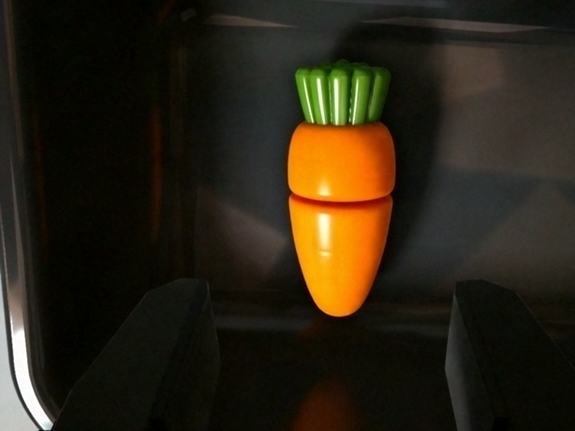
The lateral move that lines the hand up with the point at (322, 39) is 6 millimetres to the left.
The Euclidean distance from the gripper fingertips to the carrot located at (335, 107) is 78 millimetres.
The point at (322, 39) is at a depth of 204 millimetres.
